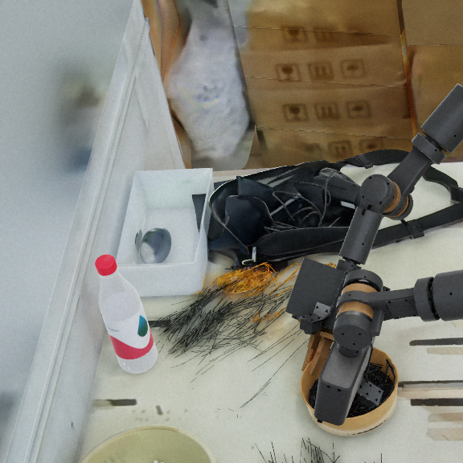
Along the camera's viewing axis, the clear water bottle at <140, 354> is 2.2 m out.
